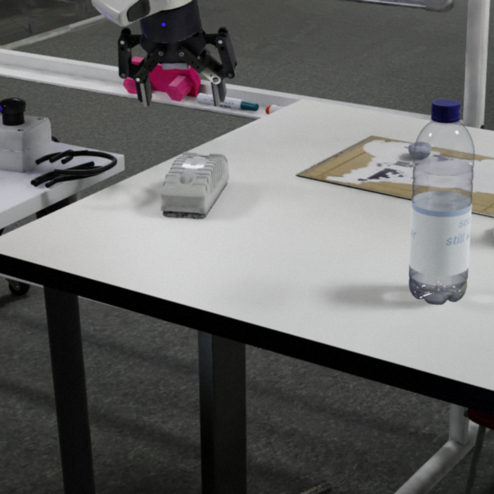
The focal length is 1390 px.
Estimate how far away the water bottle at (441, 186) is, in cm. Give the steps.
Physical size ≈ 19.4 cm
Edges: (436, 304), (445, 123)
Size in the image = √((445 - 436)² + (304 - 123)²) = 181 px
Distance from the camera = focal length × physical size / size in the image = 1390 × 19.4 / 181 = 149.0 cm
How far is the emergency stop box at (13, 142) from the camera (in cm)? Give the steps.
Physical size ≈ 9.9 cm
Edges: (10, 171), (19, 98)
Size in the image = √((19 - 10)² + (171 - 98)²) = 74 px
Distance from the camera = focal length × physical size / size in the image = 1390 × 9.9 / 74 = 186.0 cm
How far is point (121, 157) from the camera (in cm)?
191.3
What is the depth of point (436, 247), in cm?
144.5
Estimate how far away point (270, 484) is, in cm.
252.6
